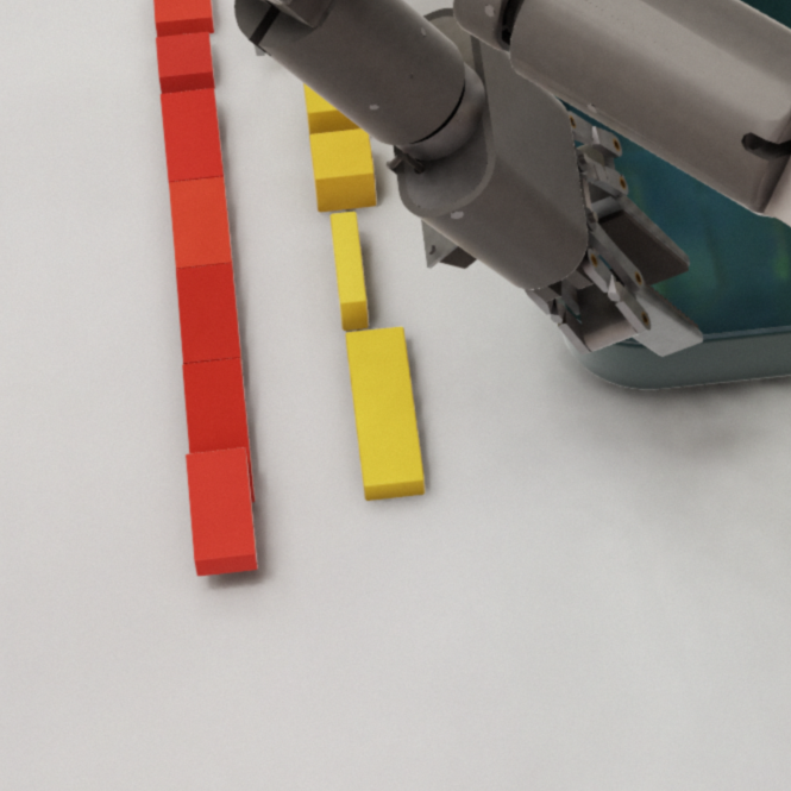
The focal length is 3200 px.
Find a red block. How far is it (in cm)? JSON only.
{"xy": [183, 120], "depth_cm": 159.3}
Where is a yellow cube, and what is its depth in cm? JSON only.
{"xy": [345, 164], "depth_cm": 155.6}
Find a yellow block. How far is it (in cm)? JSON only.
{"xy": [349, 227], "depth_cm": 153.7}
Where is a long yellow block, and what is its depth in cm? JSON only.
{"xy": [368, 377], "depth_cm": 149.4}
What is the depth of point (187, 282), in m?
1.53
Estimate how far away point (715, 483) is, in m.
1.47
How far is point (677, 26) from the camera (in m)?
1.07
